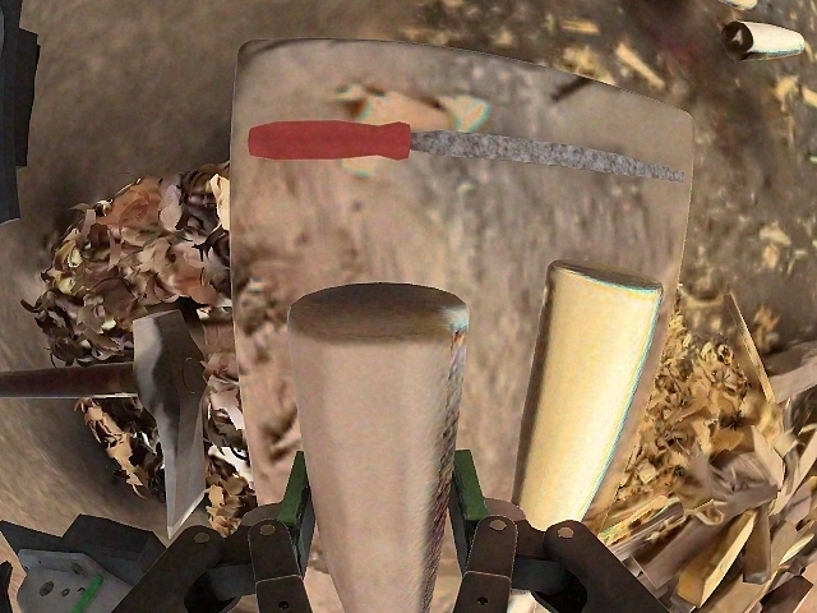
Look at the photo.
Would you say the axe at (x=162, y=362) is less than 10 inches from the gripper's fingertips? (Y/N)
Y
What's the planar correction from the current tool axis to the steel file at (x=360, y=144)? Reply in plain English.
In the plane normal to the approach direction, the tool must move to align with the steel file at (x=360, y=144) by 0.3 inches left and 4.7 inches up.
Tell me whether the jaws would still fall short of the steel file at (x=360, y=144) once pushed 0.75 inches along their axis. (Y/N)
Y
